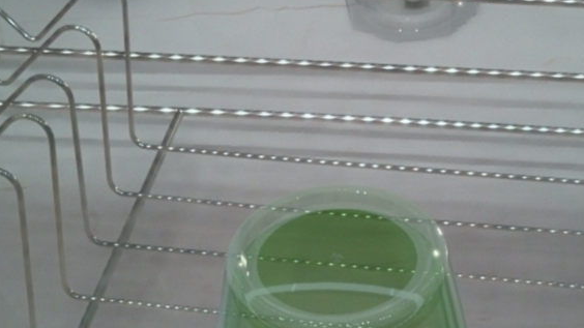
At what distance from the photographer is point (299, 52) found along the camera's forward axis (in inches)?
28.96

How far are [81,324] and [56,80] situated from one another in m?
0.087

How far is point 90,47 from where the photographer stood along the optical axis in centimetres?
75.6

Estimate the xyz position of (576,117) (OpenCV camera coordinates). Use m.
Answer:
(0.123, -0.020, 0.675)

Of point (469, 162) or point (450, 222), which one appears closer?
point (450, 222)

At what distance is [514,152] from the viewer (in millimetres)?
659

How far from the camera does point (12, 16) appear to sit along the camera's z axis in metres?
0.785

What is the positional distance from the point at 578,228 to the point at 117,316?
0.183 metres

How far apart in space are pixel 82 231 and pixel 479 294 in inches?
6.56

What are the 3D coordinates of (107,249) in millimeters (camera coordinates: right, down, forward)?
(-74, 34, 634)

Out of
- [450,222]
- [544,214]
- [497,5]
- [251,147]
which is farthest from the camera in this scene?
[497,5]

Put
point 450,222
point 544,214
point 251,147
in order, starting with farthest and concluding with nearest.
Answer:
point 251,147, point 544,214, point 450,222

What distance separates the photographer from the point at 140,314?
60.1 centimetres

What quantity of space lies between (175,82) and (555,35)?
17.8cm

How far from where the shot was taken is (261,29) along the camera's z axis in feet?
2.475

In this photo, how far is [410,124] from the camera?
62.9 centimetres

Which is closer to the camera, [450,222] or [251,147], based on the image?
[450,222]

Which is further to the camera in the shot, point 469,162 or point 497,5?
point 497,5

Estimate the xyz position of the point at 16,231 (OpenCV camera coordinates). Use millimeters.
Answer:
(-113, 28, 649)

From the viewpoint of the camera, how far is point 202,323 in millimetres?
594

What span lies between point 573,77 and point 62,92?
248 mm

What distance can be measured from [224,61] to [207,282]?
8.9 cm

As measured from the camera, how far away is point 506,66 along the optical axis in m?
0.710
